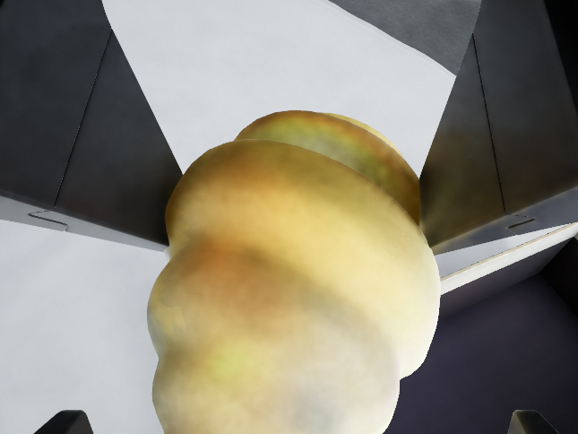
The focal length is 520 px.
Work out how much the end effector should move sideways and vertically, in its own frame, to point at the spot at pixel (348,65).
right: 1.7 cm and down: 3.4 cm
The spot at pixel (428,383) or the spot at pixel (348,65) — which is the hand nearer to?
the spot at pixel (428,383)
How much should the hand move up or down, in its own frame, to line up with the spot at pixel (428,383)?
down: 14.8 cm
